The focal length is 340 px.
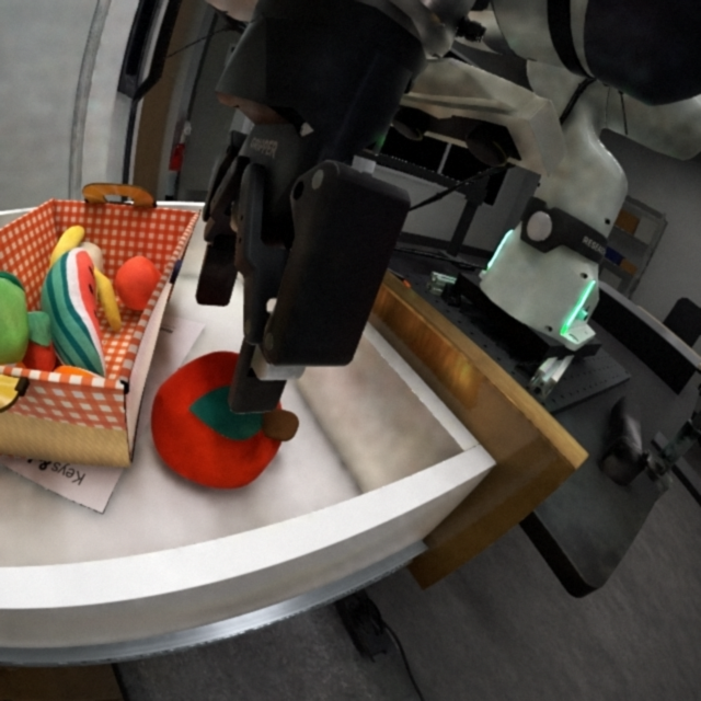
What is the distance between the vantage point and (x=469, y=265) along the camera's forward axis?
69.3 centimetres

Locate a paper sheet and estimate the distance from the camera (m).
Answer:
(71, 485), 0.147 m

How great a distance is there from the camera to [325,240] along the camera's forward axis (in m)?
0.081

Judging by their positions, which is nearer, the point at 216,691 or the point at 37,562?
the point at 37,562

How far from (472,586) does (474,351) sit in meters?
1.031

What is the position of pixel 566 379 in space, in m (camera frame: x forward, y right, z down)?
(0.386, 0.284, 0.038)

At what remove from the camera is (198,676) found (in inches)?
17.98

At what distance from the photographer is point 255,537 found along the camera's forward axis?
91 millimetres

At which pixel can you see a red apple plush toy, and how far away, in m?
(190, 417), 0.155 m

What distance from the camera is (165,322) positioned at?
0.305 meters

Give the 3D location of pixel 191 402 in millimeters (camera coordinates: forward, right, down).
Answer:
(157, -80, 26)

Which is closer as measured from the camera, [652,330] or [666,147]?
[666,147]

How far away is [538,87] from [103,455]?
22.40 inches

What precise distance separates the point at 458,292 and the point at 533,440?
36.2 centimetres

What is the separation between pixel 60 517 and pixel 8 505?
4.2 cm

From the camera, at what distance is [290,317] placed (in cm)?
8.8

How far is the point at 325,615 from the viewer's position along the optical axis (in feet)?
2.242

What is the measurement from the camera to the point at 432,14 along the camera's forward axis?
0.073m

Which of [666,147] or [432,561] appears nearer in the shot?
[432,561]

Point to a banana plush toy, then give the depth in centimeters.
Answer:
(95, 254), 25.5 centimeters
